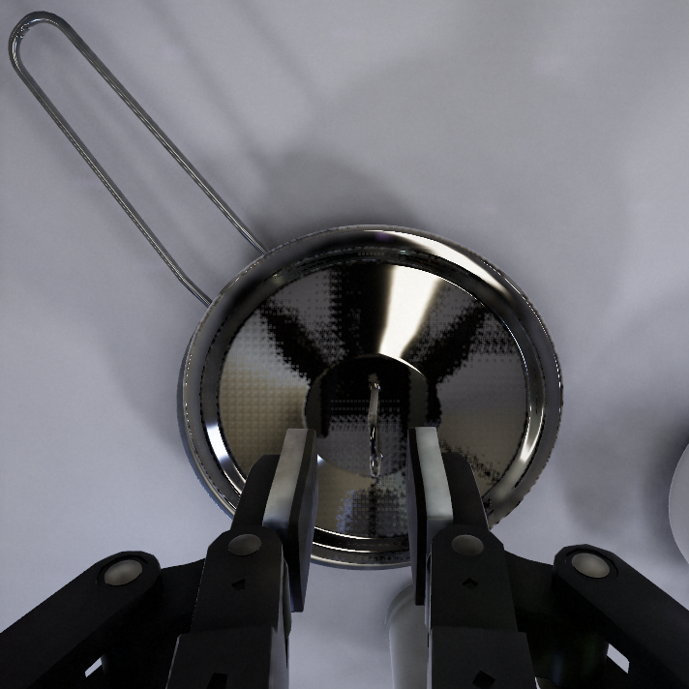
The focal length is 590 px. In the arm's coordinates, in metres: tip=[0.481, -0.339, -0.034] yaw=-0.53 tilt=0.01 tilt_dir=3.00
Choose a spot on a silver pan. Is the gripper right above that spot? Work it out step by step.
Silver pan: pixel (14, 34)
Where the gripper would land: (363, 431)
Gap right in the image ~ -0.073 m
Gap up in the image ~ 0.091 m
Image right, in the arm's axes = (cos(yaw), sin(yaw)) = (cos(-0.53), sin(-0.53)) = (0.863, -0.506)
Image up, in the arm's axes = (-sin(yaw), cos(yaw)) = (0.506, 0.863)
Move = gap right * image right + gap up * image up = -0.073 * (0.863, -0.506) + 0.091 * (0.506, 0.863) = (-0.017, 0.115) m
Target = tip + move = (0.481, -0.339) + (-0.017, 0.115) = (0.464, -0.224) m
Distance to move = sqrt((-0.017)**2 + 0.115**2) = 0.116 m
Lined up (within 0.02 m)? 0.116 >= 0.02, so no
